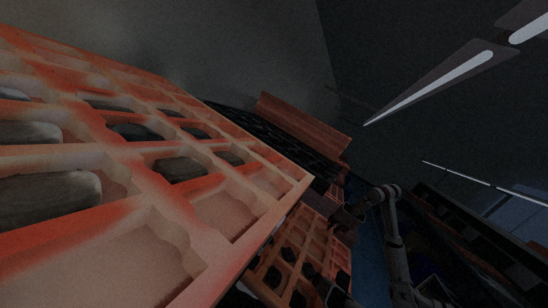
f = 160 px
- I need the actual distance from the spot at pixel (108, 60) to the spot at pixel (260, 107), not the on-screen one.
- 58.2 centimeters.
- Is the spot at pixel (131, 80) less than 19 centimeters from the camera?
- No.
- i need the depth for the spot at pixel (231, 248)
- 10.6 centimeters.
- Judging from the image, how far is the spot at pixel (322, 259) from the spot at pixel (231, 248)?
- 59.4 centimeters.
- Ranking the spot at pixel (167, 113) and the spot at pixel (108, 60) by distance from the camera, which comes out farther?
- The spot at pixel (108, 60).
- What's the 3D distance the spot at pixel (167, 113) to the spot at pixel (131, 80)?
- 17.3 centimeters.
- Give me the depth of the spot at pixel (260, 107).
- 85.4 centimeters.
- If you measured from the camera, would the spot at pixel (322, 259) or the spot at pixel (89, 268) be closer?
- The spot at pixel (89, 268).
